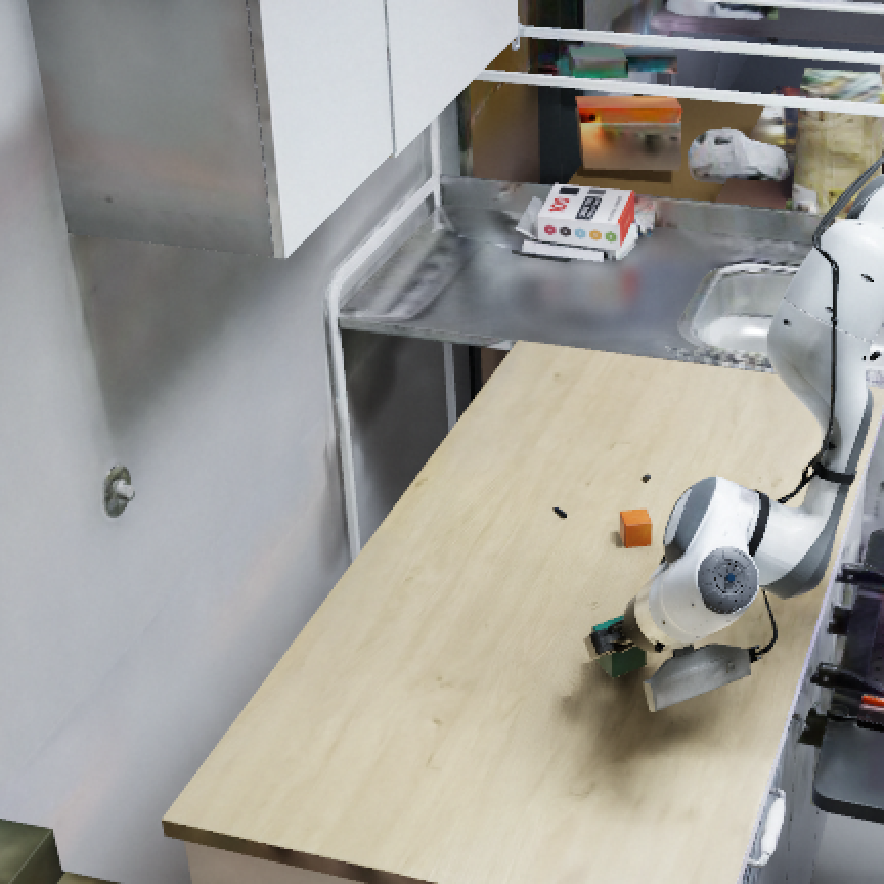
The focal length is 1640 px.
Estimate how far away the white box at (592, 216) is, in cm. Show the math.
Real size ≈ 21.9 cm
Endpoints: (526, 210), (632, 221)
Size in the image = sqrt((632 - 526)^2 + (221 - 210)^2) = 107 px
Distance = focal length * real size / size in the image = 1640 * 21.9 / 107 = 335.7 cm
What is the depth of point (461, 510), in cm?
240.9
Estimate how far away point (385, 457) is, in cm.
340.2
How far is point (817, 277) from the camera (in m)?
1.747
